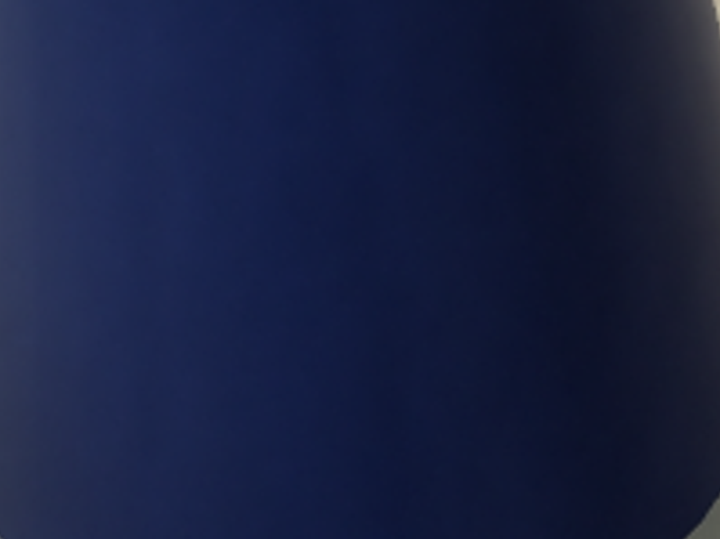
depth to the navy thread cone seen at column 291, row 338: 0.521 metres.
distance the surface at column 454, row 446 to the navy thread cone seen at column 291, row 338: 0.020 metres.
depth to the surface at column 262, row 403: 0.528 metres.
the surface at column 200, row 189 / the surface at column 392, row 504 distance: 0.041 metres.
sensor-to-surface at column 200, row 189 distance: 0.509 metres.
the surface at column 700, row 302 distance to camera: 0.545 metres.
